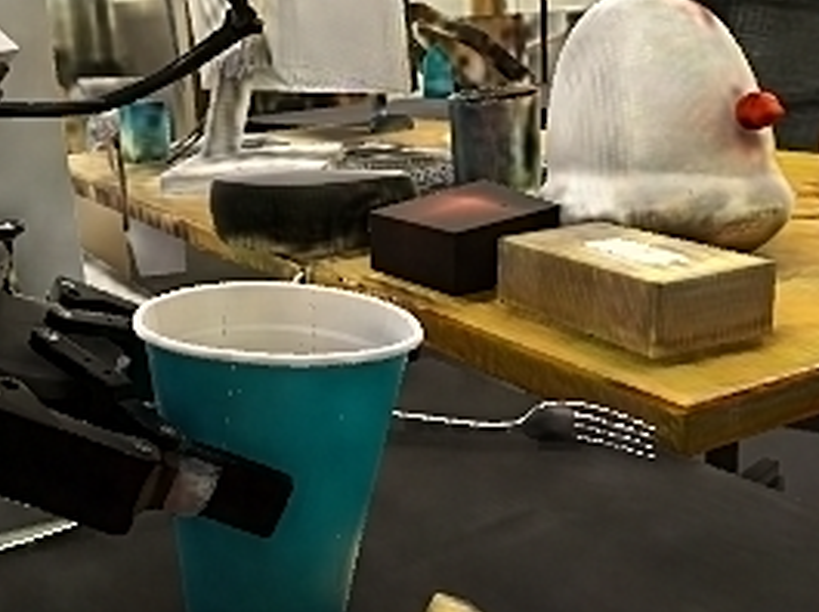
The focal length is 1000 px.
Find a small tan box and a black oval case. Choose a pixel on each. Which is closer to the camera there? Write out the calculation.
Small tan box: at (604, 298), depth: about 59.3 cm
Black oval case: at (316, 199), depth: about 86.9 cm
Depths: 59.3 < 86.9
Closer to the camera: small tan box
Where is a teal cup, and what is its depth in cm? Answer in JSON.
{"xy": [344, 369], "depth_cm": 31.9}
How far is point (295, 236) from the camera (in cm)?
88.0
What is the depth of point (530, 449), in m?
0.52
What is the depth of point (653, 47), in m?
0.71
